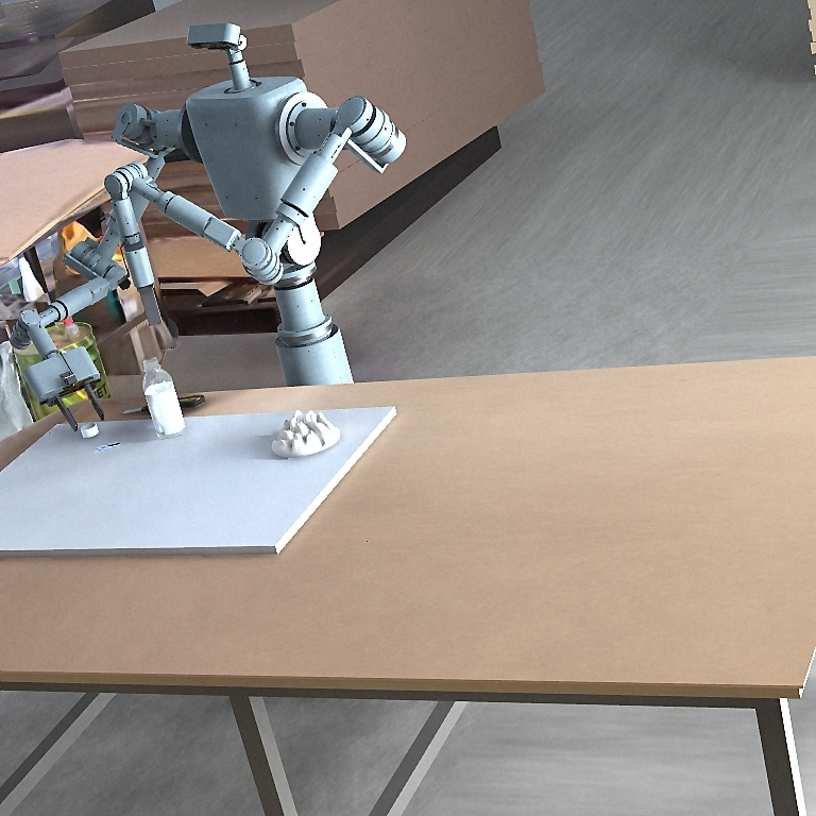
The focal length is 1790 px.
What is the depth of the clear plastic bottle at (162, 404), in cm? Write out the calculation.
Physical size ~ 18.8 cm
Endpoints: (150, 358), (172, 437)
Size in the image = sqrt((172 - 150)**2 + (437 - 358)**2) = 82 px
Depth = focal length * physical size / size in the image = 1790 * 18.8 / 82 = 410.4 cm
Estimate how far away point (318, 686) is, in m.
3.001
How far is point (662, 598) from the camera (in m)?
2.959
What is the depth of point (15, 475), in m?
4.072
